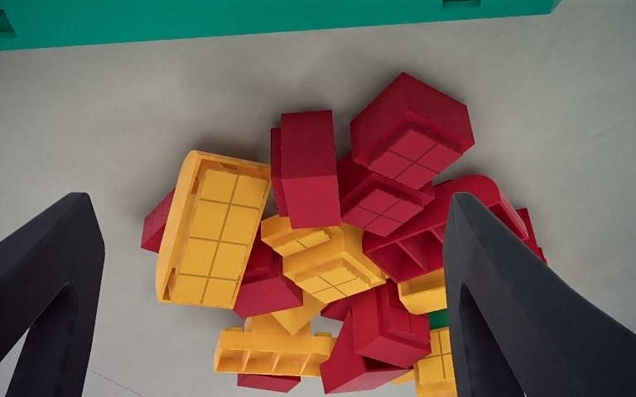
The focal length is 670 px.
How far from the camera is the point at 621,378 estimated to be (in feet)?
0.205

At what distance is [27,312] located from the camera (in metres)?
0.087

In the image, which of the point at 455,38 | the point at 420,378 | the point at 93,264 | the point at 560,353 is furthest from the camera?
the point at 420,378

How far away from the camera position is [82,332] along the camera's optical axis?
0.106 meters

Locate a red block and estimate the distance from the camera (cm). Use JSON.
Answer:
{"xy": [291, 176], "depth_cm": 23.5}

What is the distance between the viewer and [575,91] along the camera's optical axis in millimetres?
251

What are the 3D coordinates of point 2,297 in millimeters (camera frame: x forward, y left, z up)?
(81, 38, -12)

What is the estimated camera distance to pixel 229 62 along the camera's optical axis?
0.233 metres

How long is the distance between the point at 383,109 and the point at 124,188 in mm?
119

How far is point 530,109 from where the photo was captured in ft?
0.848

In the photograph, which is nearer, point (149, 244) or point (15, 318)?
point (15, 318)

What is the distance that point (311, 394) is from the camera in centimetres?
49.4

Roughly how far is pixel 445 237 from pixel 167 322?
305 millimetres

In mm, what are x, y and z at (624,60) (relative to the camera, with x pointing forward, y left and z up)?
(240, -109, 49)

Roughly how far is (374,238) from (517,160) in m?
0.069

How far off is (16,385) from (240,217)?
166 mm

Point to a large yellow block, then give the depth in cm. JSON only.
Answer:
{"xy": [224, 229], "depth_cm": 26.2}

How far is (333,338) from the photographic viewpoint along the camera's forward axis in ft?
1.177

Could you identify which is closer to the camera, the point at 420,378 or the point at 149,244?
the point at 149,244
